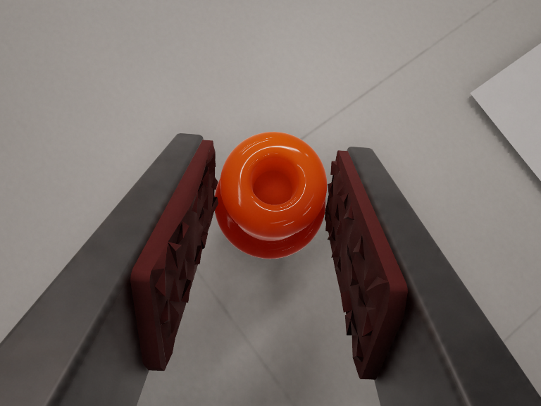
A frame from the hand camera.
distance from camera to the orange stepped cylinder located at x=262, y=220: 0.053 meters.
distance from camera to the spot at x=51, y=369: 0.026 meters.
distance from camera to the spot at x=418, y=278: 0.037 meters.
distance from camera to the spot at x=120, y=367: 0.035 meters.
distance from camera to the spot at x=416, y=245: 0.042 meters.
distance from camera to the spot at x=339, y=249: 0.061 meters.
